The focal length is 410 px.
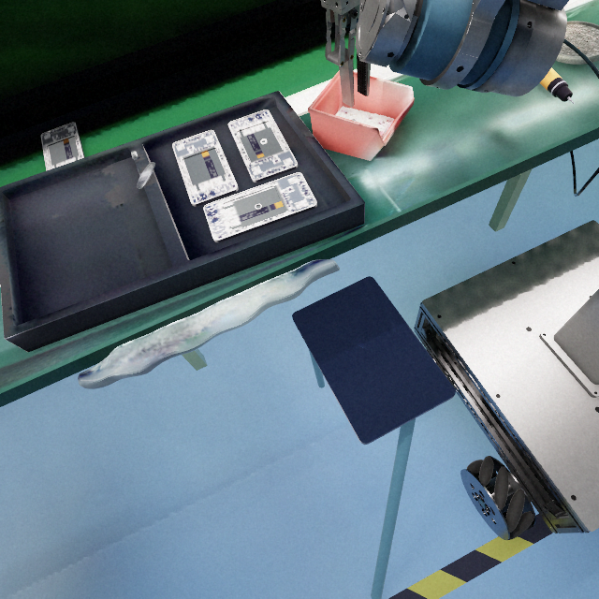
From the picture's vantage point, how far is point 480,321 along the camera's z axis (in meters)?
1.03

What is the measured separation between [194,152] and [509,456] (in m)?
0.98

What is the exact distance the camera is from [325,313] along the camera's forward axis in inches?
36.95

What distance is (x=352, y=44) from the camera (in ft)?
1.88

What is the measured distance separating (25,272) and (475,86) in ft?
2.13

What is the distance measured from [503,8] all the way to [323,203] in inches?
14.31

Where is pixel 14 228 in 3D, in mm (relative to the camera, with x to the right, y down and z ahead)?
(-472, -117, 681)

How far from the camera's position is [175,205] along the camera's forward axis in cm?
66.3

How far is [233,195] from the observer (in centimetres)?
64.9

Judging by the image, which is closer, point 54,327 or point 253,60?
point 54,327

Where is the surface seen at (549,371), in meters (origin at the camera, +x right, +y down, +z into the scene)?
(0.578, 0.165, 0.947)

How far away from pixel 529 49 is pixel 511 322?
0.84m

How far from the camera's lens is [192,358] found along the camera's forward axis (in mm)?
1326

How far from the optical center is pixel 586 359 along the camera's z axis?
0.90 m

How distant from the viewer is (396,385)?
2.730 ft

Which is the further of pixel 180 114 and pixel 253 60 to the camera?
pixel 253 60
